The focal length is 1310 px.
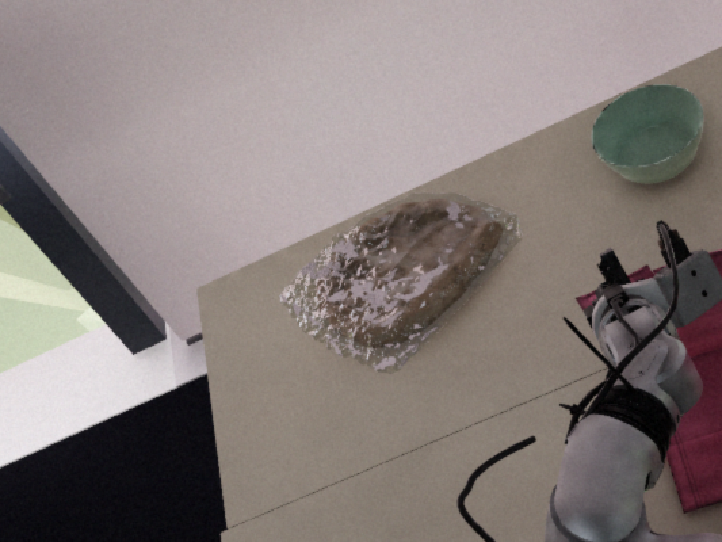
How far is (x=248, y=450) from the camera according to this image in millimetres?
1578

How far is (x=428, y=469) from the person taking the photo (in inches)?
57.12

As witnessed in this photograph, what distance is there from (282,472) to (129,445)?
73.3 cm

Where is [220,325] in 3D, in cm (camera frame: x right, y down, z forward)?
(-18.6, 7.2, 173.4)

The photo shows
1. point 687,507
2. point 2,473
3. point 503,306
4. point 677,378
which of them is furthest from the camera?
point 2,473

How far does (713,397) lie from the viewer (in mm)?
1332

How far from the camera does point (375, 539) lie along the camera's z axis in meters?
1.422

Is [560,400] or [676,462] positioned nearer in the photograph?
[676,462]

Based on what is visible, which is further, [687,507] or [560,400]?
[560,400]

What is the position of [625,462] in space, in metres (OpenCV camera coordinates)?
(0.185, 0.134, 0.918)

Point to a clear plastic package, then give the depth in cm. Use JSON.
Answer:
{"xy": [436, 243], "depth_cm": 159.9}

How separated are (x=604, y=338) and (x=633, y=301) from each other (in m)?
0.040

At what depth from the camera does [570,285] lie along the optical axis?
1.531 m

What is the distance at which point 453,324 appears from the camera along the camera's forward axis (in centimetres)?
156.8

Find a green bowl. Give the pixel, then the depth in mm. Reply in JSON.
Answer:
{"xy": [646, 152], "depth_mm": 1604}

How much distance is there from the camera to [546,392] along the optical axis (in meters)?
1.450

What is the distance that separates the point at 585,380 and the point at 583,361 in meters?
0.026

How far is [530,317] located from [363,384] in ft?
0.702

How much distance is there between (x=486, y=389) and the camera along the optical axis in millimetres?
1487
